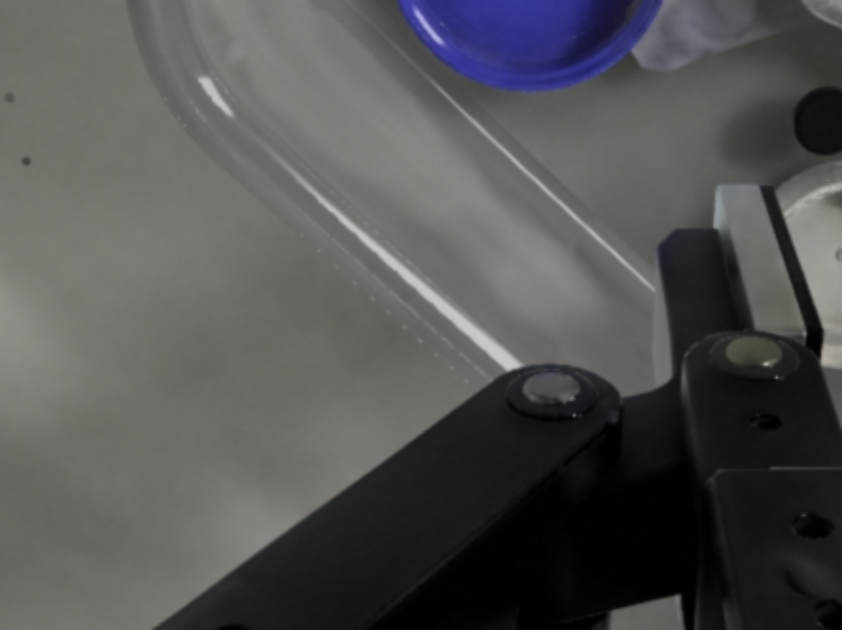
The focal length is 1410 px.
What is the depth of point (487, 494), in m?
0.11
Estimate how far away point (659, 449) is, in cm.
11.9
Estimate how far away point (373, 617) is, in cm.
9.4
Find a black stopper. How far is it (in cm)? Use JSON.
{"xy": [841, 118], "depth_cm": 20.9}
